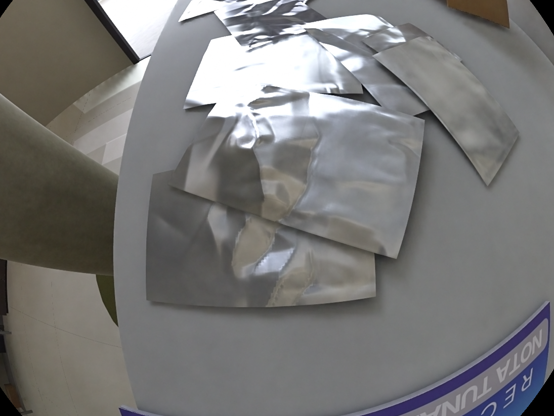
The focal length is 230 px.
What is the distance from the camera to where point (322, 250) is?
9.4 centimetres

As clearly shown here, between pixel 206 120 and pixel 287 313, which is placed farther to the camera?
pixel 206 120

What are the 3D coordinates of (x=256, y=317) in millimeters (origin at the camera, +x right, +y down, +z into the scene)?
(-9, 49, 92)

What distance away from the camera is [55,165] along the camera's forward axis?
13.9cm

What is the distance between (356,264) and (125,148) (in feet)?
0.538

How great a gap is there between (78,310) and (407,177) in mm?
1576

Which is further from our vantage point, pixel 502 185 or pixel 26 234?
pixel 26 234

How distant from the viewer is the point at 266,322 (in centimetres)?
9.1

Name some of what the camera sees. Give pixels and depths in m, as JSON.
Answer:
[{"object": "foil bag", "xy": [410, 65], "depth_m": 0.112}, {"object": "foil sachet", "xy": [285, 179], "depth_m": 0.103}]

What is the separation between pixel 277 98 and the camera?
11.8 cm

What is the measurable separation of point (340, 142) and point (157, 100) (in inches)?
5.45

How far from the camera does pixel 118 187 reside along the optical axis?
4.92 inches

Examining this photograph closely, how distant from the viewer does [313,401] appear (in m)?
0.077

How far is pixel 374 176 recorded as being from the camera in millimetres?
96

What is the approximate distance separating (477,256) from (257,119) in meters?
0.139

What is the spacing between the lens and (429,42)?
11.9cm

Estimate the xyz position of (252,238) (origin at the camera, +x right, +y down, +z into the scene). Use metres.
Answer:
(-0.011, 0.014, 0.100)
